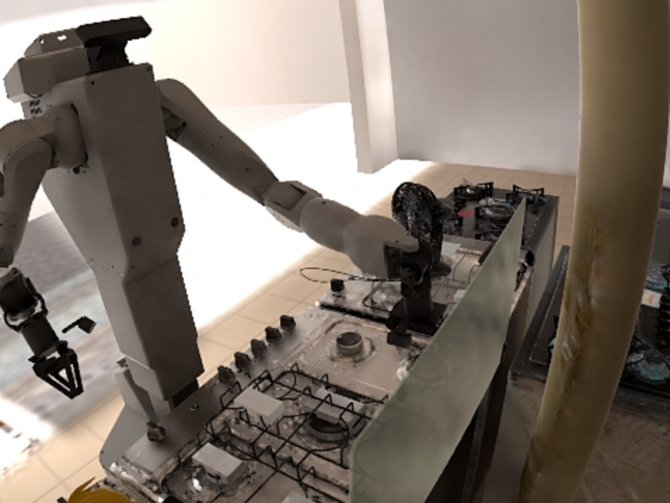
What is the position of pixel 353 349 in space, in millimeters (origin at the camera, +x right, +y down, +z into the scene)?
(47, 235, 1164)

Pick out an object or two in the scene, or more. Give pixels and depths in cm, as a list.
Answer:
- glass stove lid (380,470): 49.3 cm

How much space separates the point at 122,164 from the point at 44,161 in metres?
0.175

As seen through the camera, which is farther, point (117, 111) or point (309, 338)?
point (309, 338)

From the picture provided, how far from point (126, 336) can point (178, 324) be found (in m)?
0.147

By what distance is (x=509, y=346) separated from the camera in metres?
1.379

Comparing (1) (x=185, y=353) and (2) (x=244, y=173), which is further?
(1) (x=185, y=353)

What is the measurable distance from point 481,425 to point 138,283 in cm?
99.8

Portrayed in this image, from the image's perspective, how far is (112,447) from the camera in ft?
4.925

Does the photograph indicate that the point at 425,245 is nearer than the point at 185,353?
Yes

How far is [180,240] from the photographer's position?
46.51 inches

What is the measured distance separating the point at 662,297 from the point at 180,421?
134.1 centimetres

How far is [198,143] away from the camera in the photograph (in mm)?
1187

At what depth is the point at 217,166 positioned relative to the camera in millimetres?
1208

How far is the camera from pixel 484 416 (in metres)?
1.265

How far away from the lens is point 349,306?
54.17 inches

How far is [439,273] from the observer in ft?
4.503

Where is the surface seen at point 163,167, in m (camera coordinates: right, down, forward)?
(-0.394, -0.197, 1.077)
